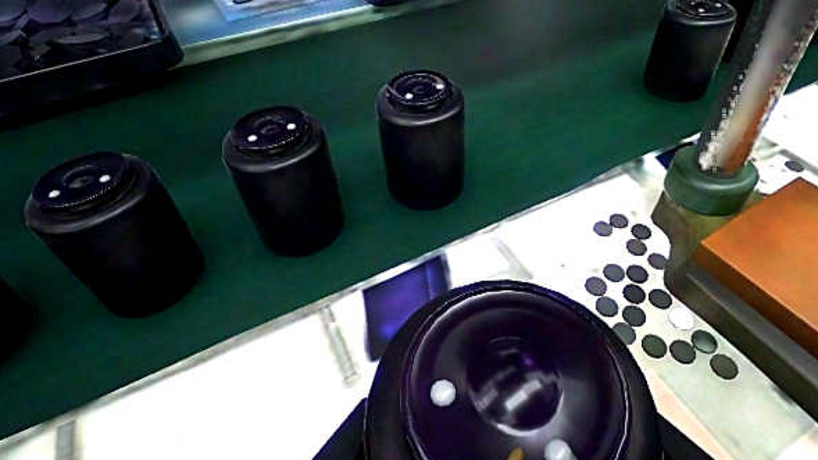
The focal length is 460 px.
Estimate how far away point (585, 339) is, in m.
0.098
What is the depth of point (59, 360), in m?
0.269
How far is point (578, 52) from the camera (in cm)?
54.1
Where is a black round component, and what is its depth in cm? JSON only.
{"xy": [575, 381], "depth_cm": 9.1}
